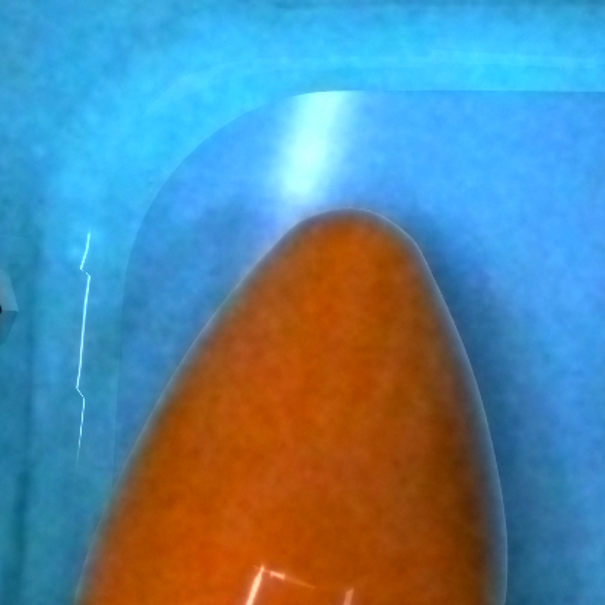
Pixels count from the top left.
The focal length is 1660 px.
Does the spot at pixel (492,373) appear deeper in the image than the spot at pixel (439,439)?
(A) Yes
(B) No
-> (A)
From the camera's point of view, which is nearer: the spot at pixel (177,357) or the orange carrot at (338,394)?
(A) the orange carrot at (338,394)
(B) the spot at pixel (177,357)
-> (A)
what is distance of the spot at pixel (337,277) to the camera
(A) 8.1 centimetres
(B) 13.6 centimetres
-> (B)
